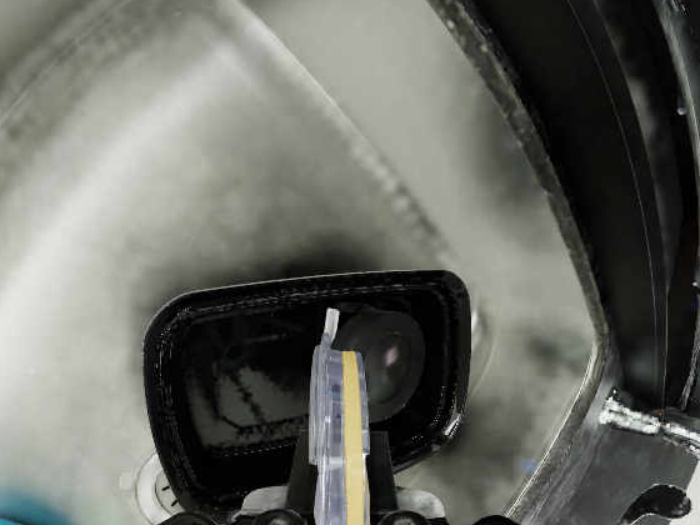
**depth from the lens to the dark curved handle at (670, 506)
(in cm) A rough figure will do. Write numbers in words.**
Fourteen centimetres.

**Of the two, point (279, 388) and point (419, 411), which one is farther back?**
Point (419, 411).

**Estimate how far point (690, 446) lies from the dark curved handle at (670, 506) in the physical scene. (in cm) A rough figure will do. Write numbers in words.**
Five centimetres.

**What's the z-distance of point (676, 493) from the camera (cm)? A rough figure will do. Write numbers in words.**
Fourteen centimetres.

